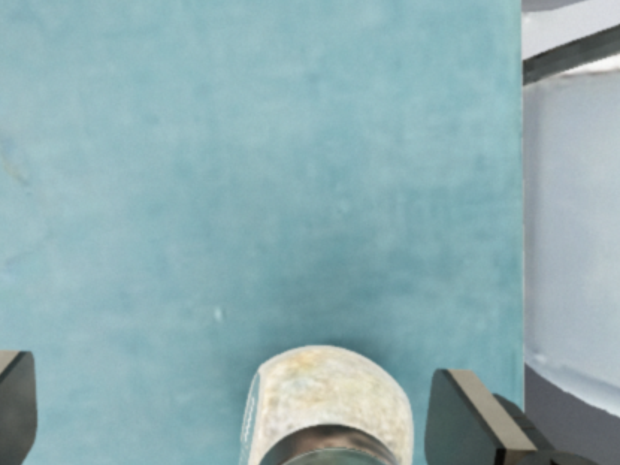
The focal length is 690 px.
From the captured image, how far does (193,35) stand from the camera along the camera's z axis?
1.078 ft

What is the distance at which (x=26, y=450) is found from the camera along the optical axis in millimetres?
134

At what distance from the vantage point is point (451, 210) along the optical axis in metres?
0.355

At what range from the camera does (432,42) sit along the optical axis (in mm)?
340

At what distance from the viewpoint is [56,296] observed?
34.4 centimetres

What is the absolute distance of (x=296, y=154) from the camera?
1.126 ft

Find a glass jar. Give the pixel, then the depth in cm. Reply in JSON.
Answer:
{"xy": [368, 396], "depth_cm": 29.7}
